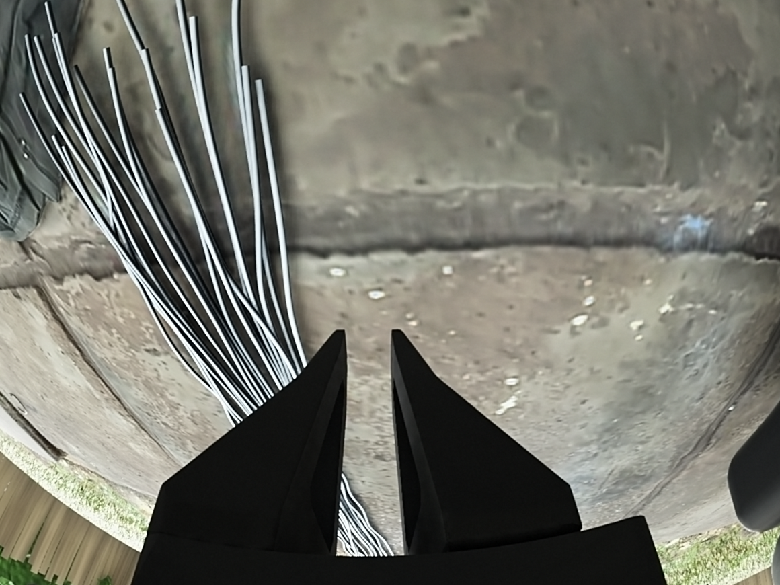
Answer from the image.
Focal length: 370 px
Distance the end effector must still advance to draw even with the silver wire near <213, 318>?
3.1 in
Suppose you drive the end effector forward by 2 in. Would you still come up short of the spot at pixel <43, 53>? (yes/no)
yes
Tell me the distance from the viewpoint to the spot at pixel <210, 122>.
5.2 in
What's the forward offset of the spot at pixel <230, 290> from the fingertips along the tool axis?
2.8 in
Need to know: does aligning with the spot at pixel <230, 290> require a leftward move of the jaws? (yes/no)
yes
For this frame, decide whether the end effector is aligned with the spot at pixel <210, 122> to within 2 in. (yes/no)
no
